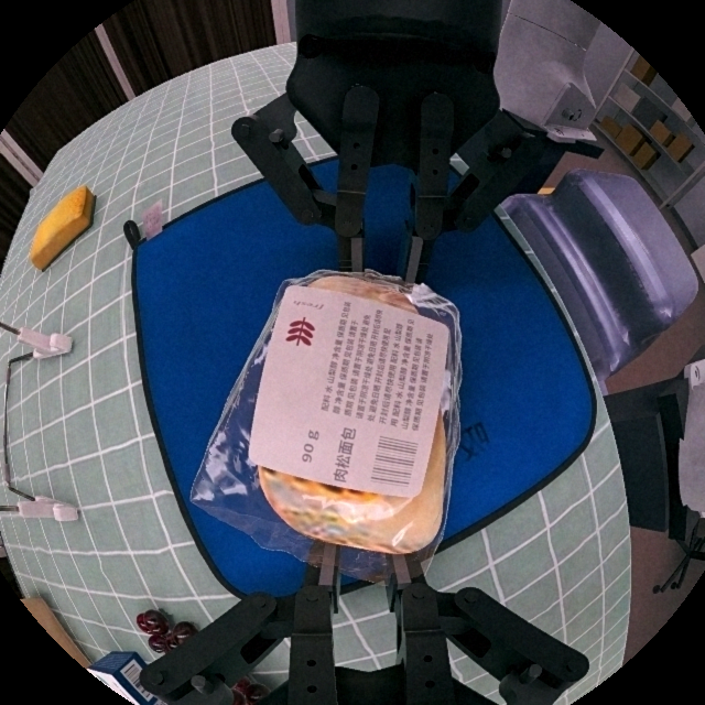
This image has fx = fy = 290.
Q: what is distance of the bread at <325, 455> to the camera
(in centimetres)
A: 8.4 centimetres
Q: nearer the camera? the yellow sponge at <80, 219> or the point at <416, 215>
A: the point at <416, 215>
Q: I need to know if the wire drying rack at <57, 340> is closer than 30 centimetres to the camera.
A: yes
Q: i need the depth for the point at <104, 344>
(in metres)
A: 0.166 metres
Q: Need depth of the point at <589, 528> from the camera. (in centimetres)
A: 13.3 centimetres
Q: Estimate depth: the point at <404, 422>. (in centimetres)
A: 9.1 centimetres
